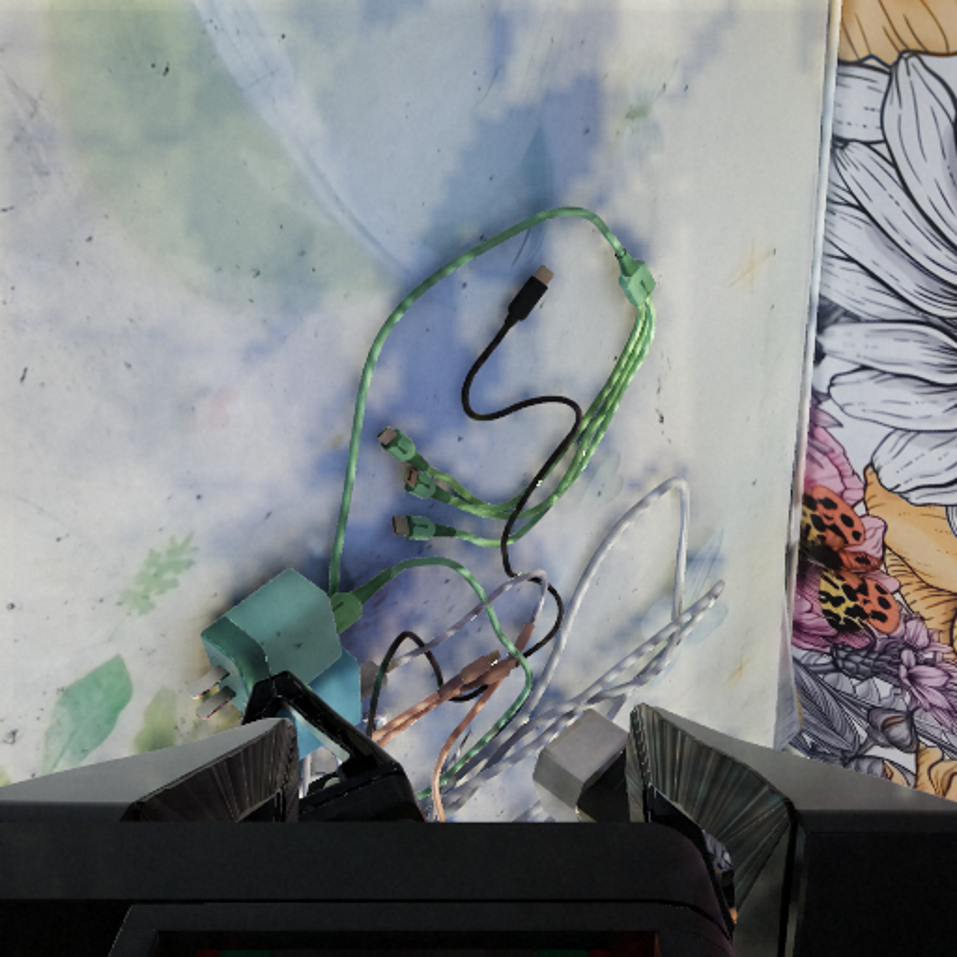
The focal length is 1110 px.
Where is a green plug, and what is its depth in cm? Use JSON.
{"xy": [285, 619], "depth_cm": 42.0}
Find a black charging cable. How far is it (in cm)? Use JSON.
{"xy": [533, 294], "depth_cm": 45.7}
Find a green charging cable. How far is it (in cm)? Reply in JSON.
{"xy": [634, 273], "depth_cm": 49.2}
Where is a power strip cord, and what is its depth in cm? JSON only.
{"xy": [458, 799], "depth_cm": 60.7}
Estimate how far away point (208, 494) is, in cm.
39.7
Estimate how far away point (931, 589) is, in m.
0.778
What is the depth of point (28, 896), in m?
0.085
